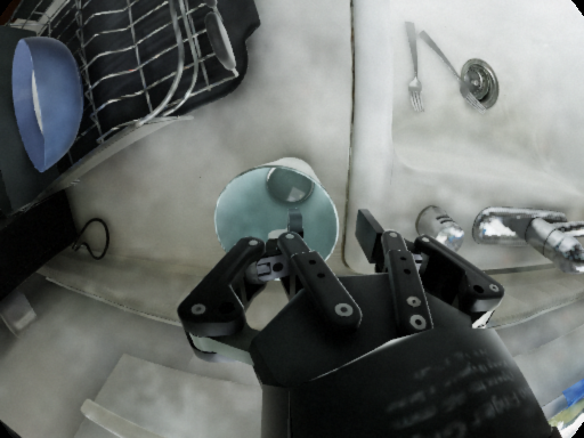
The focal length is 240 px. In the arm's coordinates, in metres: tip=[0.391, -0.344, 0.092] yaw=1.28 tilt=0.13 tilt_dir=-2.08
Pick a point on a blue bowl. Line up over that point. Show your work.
Blue bowl: pixel (55, 84)
Going straight down, the gripper lands at: (325, 202)
Offset right in the picture ≈ -0.252 m
Offset up in the picture ≈ 0.130 m
Picture right, in the arm's axes = (cos(yaw), sin(yaw)) = (cos(1.28), sin(1.28)) = (0.287, 0.958)
Picture up, in the arm's axes = (-sin(yaw), cos(yaw)) = (-0.958, 0.287)
Move = offset right * picture right + offset up * picture up = -0.252 * (0.287, 0.958) + 0.130 * (-0.958, 0.287) = (-0.197, -0.204) m
New position = tip + move = (0.391, -0.344) + (-0.197, -0.204) = (0.194, -0.548) m
Length of the move = sqrt((-0.197)^2 + (-0.204)^2) = 0.284 m
Lined up to begin with (within 0.02 m)? 0.284 >= 0.02, so no
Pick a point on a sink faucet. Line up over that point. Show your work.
Sink faucet: pixel (505, 227)
Going straight down, the gripper lands at: (325, 202)
Offset right in the picture ≈ 0.273 m
Offset up in the picture ≈ -0.038 m
Picture right, in the arm's axes = (cos(yaw), sin(yaw)) = (cos(1.28), sin(1.28)) = (0.287, 0.958)
Picture up, in the arm's axes = (-sin(yaw), cos(yaw)) = (-0.958, 0.287)
Move = offset right * picture right + offset up * picture up = 0.273 * (0.287, 0.958) + (-0.038) * (-0.958, 0.287) = (0.115, 0.251) m
New position = tip + move = (0.391, -0.344) + (0.115, 0.251) = (0.506, -0.093) m
Length of the move = sqrt(0.115^2 + 0.251^2) = 0.276 m
Lined up to begin with (within 0.02 m)? 0.276 >= 0.02, so no
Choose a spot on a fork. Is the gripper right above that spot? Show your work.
Fork: pixel (414, 83)
Going straight down, the gripper lands at: (325, 202)
Offset right in the picture ≈ 0.174 m
Offset up in the picture ≈ 0.157 m
Picture right, in the arm's axes = (cos(yaw), sin(yaw)) = (cos(1.28), sin(1.28)) = (0.287, 0.958)
Picture up, in the arm's axes = (-sin(yaw), cos(yaw)) = (-0.958, 0.287)
Move = offset right * picture right + offset up * picture up = 0.174 * (0.287, 0.958) + 0.157 * (-0.958, 0.287) = (-0.100, 0.212) m
New position = tip + move = (0.391, -0.344) + (-0.100, 0.212) = (0.291, -0.132) m
Length of the move = sqrt((-0.100)^2 + 0.212^2) = 0.234 m
Lined up (within 0.02 m)? 0.234 >= 0.02, so no
